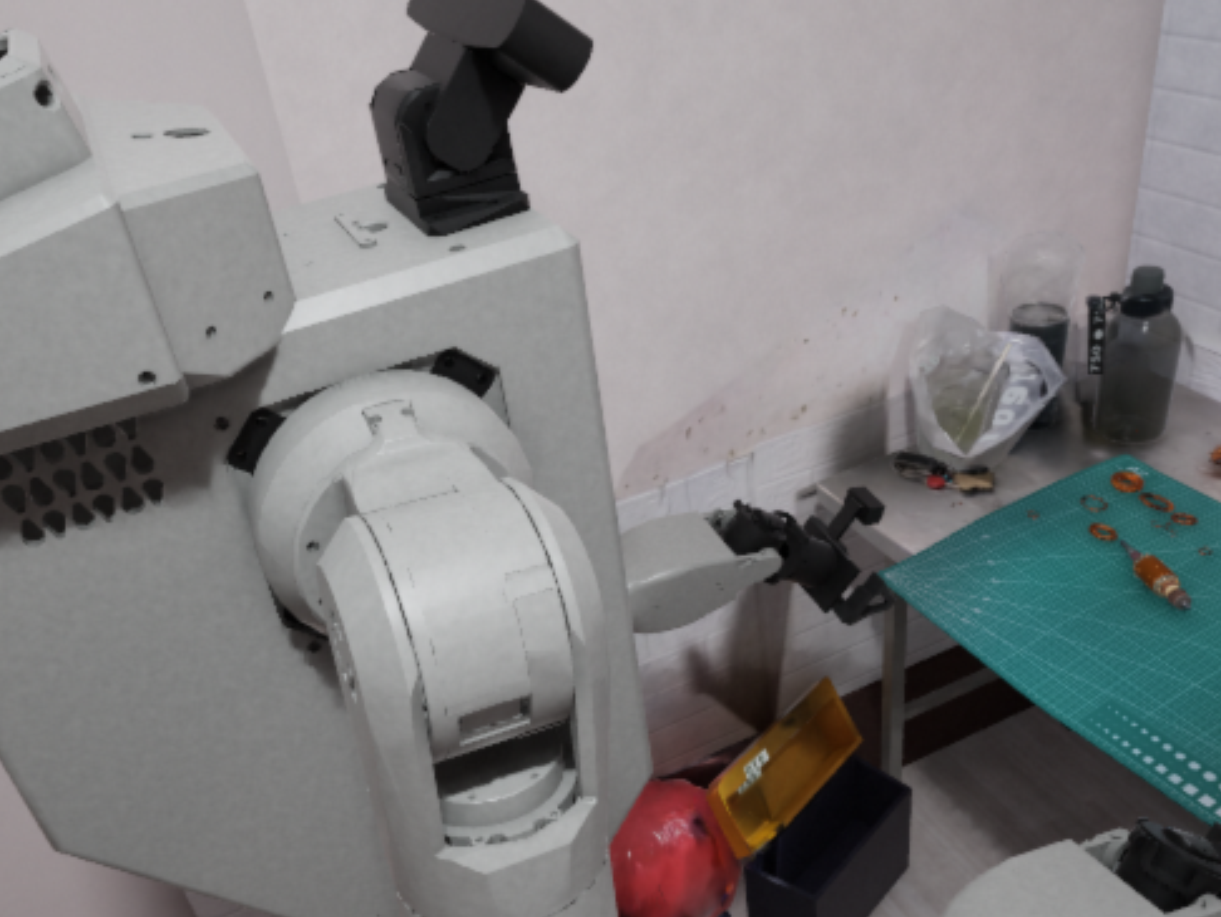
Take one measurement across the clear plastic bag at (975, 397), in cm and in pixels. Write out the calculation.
Real span ≈ 21.1 cm
Edges: (952, 467), (998, 331)
Span in the image = √((998 - 952)² + (467 - 331)²) = 144 px
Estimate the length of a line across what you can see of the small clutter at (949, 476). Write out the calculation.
Real span ≈ 14.3 cm
Edges: (894, 465), (992, 485)
Span in the image = √((992 - 894)² + (485 - 465)²) = 100 px
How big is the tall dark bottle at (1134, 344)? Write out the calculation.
Real span ≈ 25.1 cm
Edges: (1132, 273), (1138, 441)
Span in the image = √((1138 - 1132)² + (441 - 273)²) = 168 px
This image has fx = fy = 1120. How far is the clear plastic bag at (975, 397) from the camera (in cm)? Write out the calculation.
Distance from the camera = focal length × real span / span in the image = 1120 × 21.1 / 144 = 164.1 cm
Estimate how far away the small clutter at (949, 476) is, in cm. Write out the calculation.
Distance from the camera = focal length × real span / span in the image = 1120 × 14.3 / 100 = 160.2 cm
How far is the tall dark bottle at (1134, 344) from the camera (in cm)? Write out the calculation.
Distance from the camera = focal length × real span / span in the image = 1120 × 25.1 / 168 = 167.3 cm
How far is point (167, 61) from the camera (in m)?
1.171
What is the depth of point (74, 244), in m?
0.464
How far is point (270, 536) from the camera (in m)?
0.573
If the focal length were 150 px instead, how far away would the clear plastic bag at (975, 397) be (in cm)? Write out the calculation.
Distance from the camera = focal length × real span / span in the image = 150 × 21.1 / 144 = 22.0 cm
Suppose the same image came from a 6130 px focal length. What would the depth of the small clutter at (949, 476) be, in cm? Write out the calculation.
Distance from the camera = focal length × real span / span in the image = 6130 × 14.3 / 100 = 876.6 cm
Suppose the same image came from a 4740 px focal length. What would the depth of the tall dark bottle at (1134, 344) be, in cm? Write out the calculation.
Distance from the camera = focal length × real span / span in the image = 4740 × 25.1 / 168 = 708.2 cm
